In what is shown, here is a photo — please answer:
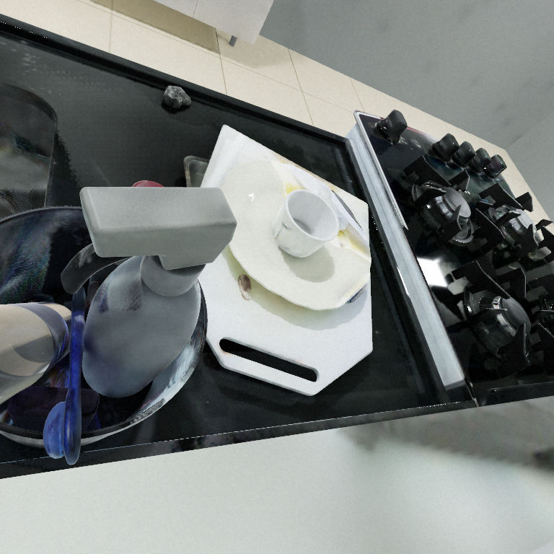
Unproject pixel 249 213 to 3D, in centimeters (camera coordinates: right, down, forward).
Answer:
(-3.6, -8.3, 48.2)

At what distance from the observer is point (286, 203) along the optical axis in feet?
1.482

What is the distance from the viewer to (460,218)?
697 millimetres

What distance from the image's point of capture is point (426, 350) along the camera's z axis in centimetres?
56.1

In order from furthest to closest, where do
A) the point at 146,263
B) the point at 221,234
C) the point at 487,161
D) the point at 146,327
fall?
the point at 487,161, the point at 146,327, the point at 146,263, the point at 221,234

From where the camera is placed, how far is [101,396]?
0.327m

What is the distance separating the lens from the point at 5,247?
0.266 meters

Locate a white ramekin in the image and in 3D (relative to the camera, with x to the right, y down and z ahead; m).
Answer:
[292, 222], at (0.019, -0.065, 0.441)

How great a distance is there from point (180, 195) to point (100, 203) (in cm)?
3.5

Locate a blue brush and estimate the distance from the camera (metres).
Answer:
(65,412), 0.199 metres

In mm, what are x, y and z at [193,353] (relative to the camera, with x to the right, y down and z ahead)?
(-63, 57, 276)

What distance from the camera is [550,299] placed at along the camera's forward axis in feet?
2.429

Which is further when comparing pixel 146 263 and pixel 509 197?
pixel 509 197

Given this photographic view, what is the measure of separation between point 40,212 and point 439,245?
60.4cm

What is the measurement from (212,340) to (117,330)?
16.2cm

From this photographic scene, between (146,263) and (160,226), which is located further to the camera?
(146,263)

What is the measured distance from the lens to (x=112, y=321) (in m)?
0.219

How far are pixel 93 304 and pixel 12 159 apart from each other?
432 millimetres

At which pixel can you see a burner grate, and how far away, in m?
[474,275], 0.599 m

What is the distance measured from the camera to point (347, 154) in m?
0.748
